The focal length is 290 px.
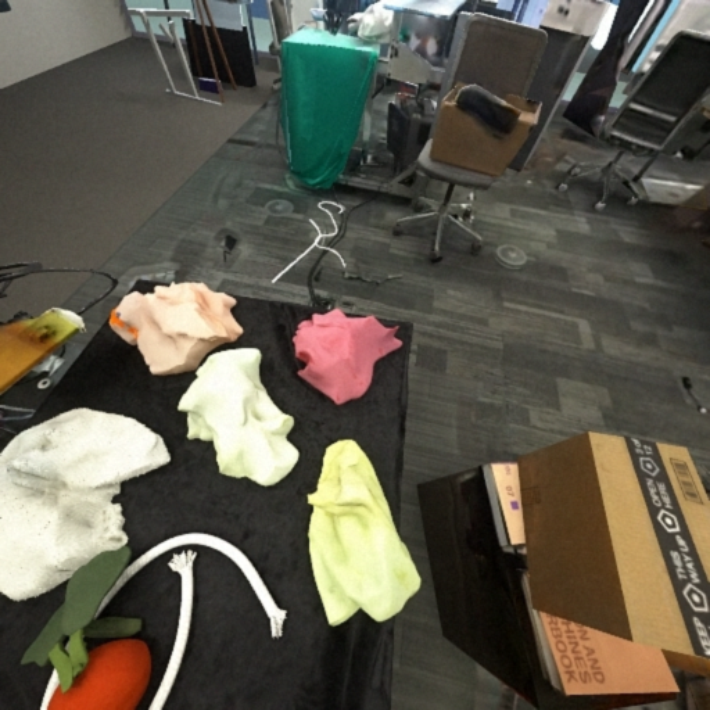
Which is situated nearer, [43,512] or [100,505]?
[43,512]

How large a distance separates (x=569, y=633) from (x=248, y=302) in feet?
3.269

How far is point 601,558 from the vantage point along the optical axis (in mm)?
515

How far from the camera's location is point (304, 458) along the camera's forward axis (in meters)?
0.469

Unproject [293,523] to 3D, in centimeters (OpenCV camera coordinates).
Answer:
(-8.8, 24.1, 42.0)

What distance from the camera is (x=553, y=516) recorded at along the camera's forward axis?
639 mm

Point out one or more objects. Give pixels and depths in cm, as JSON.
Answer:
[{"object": "yellow-green cloth", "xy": [347, 540], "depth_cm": 37.9}, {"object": "pale green cloth", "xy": [211, 402], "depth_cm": 43.0}, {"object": "closed cardboard box", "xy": [642, 552], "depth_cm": 50.0}, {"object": "white rope", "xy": [258, 587], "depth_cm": 36.9}]

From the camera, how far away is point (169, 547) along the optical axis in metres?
0.386

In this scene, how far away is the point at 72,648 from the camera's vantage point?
0.287 m

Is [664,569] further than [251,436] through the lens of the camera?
Yes

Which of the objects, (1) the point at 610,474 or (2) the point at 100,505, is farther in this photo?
(1) the point at 610,474

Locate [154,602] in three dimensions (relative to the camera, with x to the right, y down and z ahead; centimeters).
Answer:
(-24.8, 30.7, 36.4)

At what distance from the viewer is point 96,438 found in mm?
408

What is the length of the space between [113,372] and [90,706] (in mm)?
430

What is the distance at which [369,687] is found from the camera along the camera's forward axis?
1.111ft

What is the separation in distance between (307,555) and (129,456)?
0.282m

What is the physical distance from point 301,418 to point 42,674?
39.5cm

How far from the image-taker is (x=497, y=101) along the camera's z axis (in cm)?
141.4
